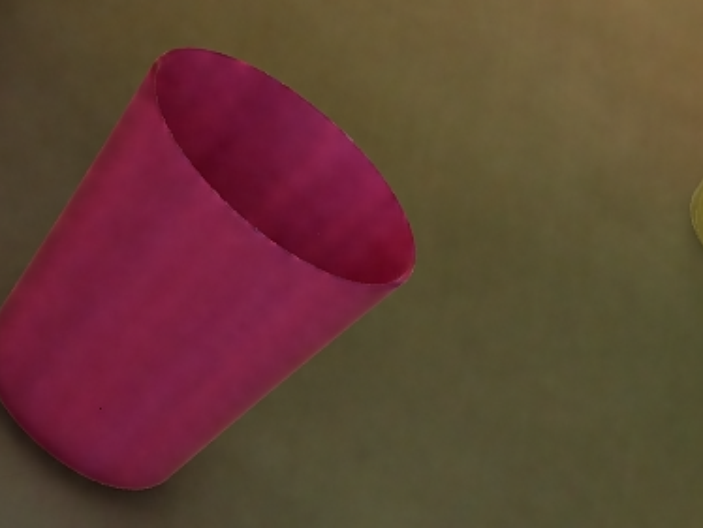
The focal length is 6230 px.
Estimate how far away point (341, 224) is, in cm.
145.6
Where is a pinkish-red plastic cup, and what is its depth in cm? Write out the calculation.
Pixel: (166, 254)
Opposite edges: (22, 428), (330, 120)
Apparent size = √((330 - 22)² + (428 - 120)²) = 436 px
Actual size ≈ 10.4 cm
Distance = focal length · actual size / apparent size = 6230 · 10.4 / 436 = 148.6 cm
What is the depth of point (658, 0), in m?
1.893
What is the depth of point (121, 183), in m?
1.407
